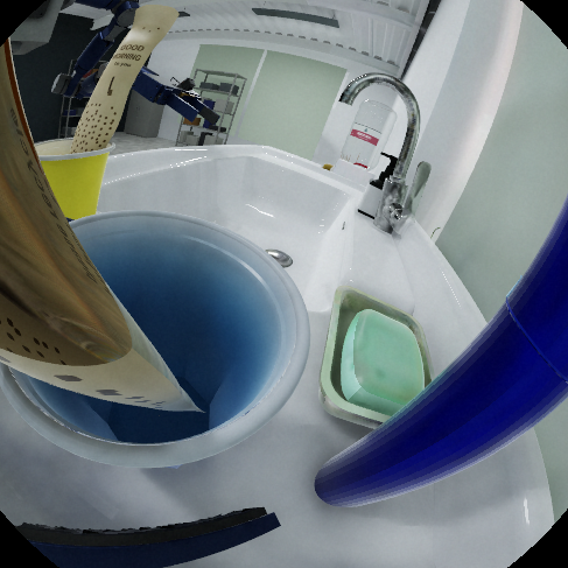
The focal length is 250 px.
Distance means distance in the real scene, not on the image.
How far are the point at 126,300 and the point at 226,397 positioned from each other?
52 millimetres

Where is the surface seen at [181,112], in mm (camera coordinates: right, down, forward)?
(-208, -346, 399)

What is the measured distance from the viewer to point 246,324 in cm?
8.0

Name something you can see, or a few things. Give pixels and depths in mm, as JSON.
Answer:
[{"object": "dark blue container", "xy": [479, 407], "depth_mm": 36}, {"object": "toothbrush sachet", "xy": [104, 110], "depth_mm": 121}, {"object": "chrome tap", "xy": [384, 219], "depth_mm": 416}, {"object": "tap lever", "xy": [421, 182], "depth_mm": 313}]

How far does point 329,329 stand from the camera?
14.8 centimetres

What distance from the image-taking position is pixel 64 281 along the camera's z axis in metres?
0.028

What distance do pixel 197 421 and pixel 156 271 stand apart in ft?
0.219

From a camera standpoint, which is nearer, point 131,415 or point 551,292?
point 551,292

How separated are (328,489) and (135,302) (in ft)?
0.348

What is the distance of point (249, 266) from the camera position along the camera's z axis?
0.253 feet

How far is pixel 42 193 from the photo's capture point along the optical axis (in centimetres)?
1.2

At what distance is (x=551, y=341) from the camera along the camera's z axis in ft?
0.083

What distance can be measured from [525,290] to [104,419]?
140 mm

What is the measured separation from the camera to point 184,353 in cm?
10.3

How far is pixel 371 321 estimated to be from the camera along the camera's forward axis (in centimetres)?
15.9

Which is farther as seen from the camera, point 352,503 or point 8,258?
point 352,503

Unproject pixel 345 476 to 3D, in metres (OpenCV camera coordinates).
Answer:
(0.022, 0.069, 0.070)
